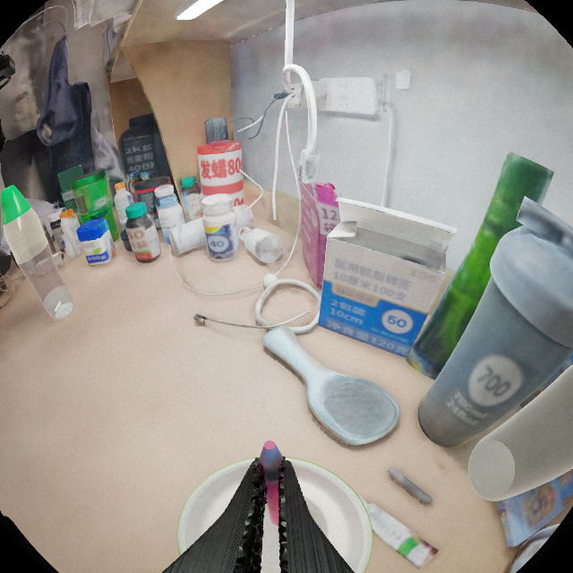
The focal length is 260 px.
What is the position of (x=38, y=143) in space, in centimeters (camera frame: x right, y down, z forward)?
(-76.8, -44.3, 43.7)

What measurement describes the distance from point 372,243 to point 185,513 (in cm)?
28.0

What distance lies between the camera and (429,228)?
213mm

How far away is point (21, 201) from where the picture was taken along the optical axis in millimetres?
204

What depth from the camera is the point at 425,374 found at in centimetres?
25.3

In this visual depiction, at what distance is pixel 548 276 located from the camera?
0.081 meters

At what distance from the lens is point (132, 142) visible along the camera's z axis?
1.743 feet

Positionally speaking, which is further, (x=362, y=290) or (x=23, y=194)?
(x=23, y=194)

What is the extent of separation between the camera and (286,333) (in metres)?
0.290

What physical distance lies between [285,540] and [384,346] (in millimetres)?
266

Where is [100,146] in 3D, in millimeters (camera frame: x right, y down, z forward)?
(-569, -429, 559)

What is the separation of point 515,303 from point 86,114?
980 mm

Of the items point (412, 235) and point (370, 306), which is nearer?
point (412, 235)

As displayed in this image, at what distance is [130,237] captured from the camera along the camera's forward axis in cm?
40.0

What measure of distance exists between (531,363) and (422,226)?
0.513 ft

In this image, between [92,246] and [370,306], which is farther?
[92,246]

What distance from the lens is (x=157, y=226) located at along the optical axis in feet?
1.788
